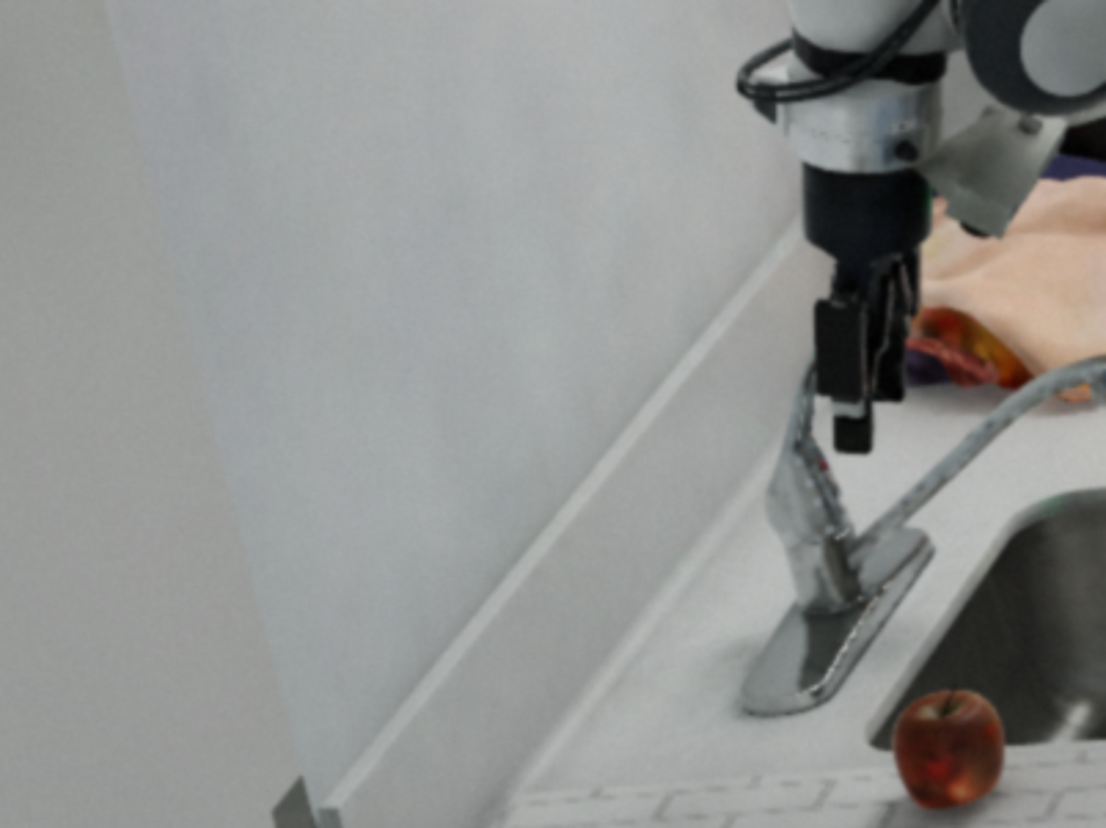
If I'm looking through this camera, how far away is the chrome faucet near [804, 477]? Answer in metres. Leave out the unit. 4.67
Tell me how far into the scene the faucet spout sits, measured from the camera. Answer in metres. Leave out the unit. 4.68
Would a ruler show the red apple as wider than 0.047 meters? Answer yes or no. yes
